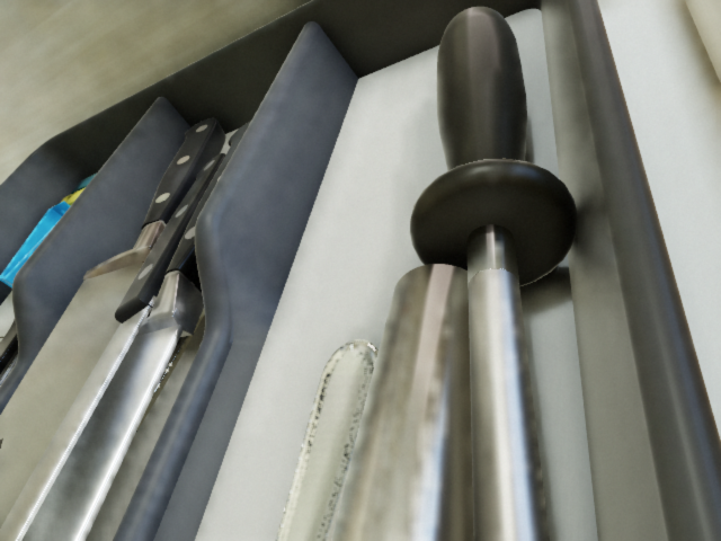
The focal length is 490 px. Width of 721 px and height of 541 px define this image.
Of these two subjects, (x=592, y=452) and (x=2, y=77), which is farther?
(x=2, y=77)

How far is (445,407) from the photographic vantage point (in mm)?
79

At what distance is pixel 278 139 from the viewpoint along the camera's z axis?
0.187 meters

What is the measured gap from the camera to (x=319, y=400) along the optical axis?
12.0 cm

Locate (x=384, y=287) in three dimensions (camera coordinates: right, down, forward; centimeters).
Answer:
(0.7, 0.5, 14.0)

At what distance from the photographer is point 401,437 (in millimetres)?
74

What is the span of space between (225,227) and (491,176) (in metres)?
0.090

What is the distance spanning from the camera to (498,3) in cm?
20.9

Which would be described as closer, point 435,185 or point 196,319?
point 435,185

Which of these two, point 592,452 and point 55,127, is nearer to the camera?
point 592,452

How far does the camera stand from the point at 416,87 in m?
0.209

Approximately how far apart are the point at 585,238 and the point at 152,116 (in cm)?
25.6

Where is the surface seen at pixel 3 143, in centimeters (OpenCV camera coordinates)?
(-28.4, -10.1, 39.2)

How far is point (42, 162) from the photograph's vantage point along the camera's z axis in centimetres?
33.5

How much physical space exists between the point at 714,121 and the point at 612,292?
9.4cm

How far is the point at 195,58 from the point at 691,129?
10.29 inches

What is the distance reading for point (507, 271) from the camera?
0.094 m
